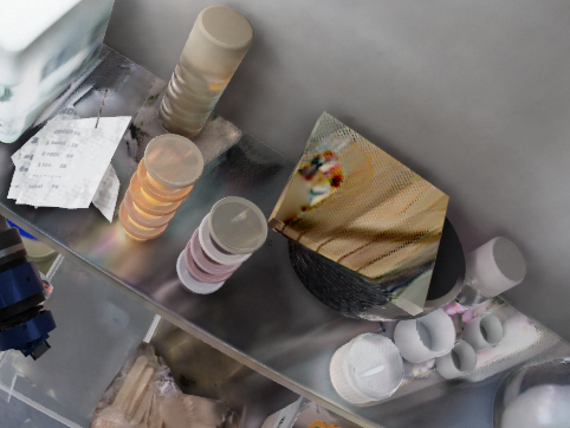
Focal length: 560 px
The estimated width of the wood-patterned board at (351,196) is 20.1 centimeters.
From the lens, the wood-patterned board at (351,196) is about 64.0 centimeters away.
